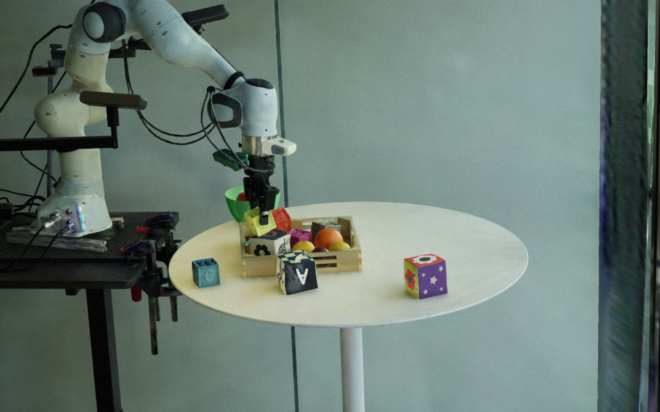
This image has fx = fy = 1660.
Operator: distance from the yellow cube at (252, 218) to the blue cube at (205, 271)?
A) 0.08 m
B) 0.18 m
Robot: B)
Operator: Distance between the patterned cube at (290, 269) and the spot at (176, 214) please
A) 2.63 m
B) 0.49 m
C) 0.85 m
D) 1.50 m
Robot: C)
Operator: Find the depth of the spot at (101, 84).
A) 4.39 m
B) 2.15 m
Robot: A)
Operator: How far off is the spot at (404, 243) from the spot at (419, 317)?
A) 1.03 m
B) 2.04 m
C) 0.52 m
Robot: C)
